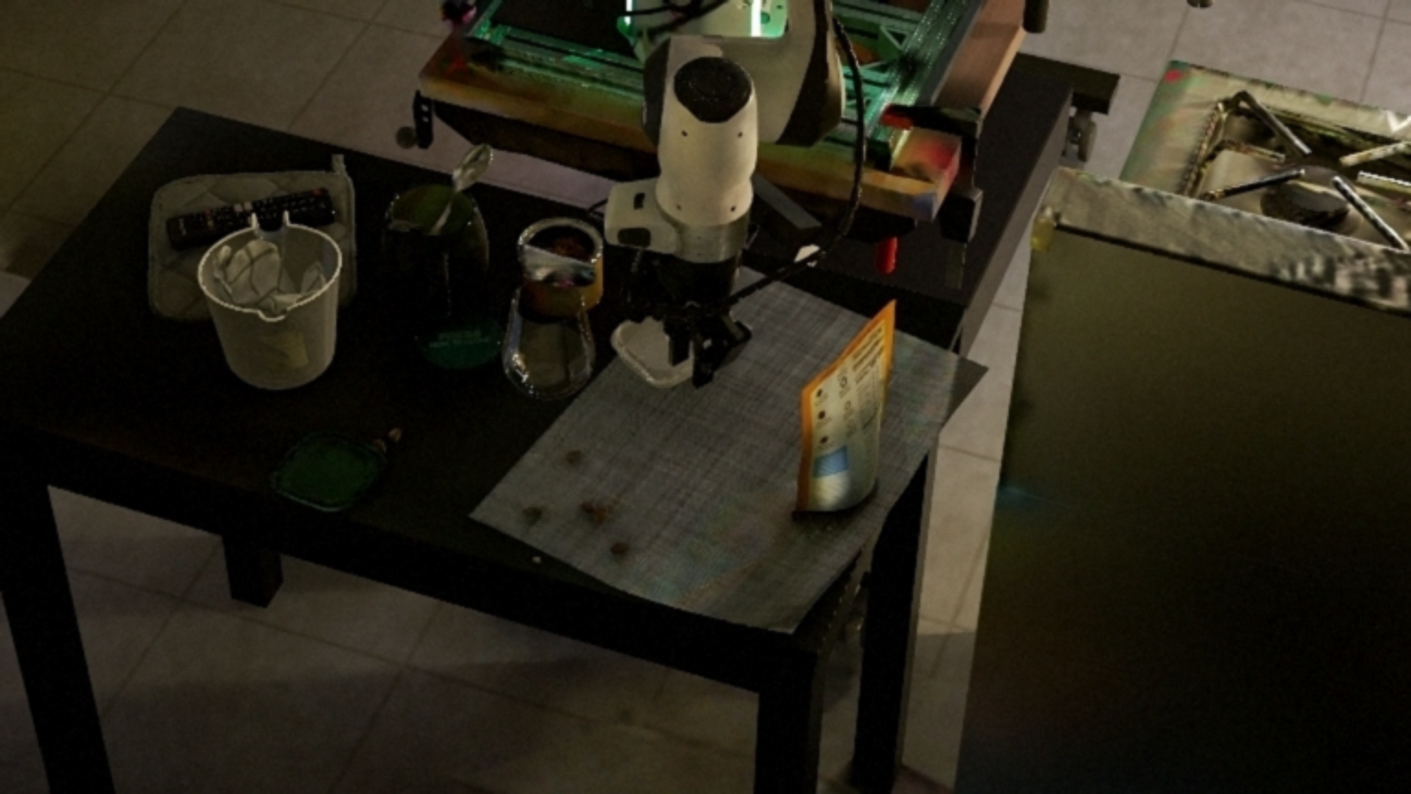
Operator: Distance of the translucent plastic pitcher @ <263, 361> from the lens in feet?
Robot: ~8.2 ft
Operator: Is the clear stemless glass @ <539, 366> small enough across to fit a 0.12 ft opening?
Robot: no
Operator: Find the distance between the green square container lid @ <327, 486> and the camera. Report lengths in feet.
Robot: ~8.0 ft
